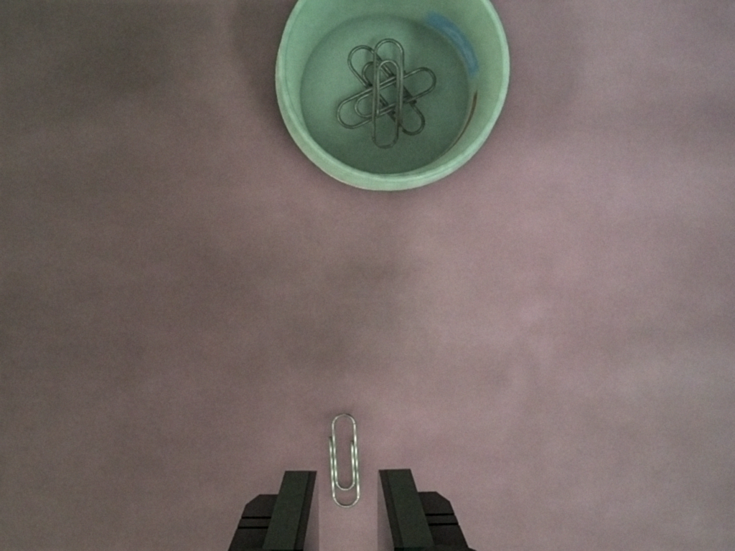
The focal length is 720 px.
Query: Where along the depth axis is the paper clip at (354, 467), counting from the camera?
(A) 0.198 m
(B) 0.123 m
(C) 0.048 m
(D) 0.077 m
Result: A
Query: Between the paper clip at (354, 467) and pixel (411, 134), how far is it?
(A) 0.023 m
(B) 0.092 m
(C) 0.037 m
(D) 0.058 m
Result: B
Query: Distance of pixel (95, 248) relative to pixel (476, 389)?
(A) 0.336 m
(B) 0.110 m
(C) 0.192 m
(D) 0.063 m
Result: B
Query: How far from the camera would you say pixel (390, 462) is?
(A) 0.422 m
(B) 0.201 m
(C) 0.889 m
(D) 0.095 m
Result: B
